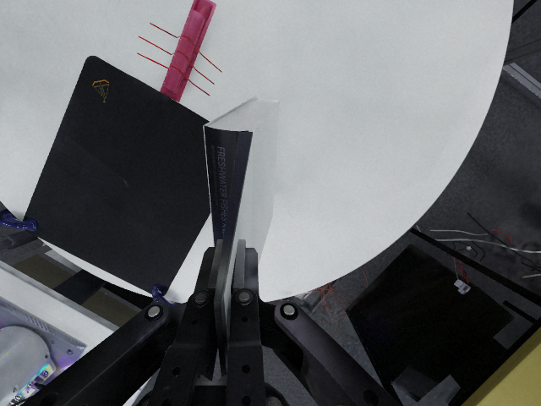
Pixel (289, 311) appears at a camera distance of four inches.
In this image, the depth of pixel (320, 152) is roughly twenty-three inches.
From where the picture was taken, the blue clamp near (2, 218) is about twenty-two inches away.
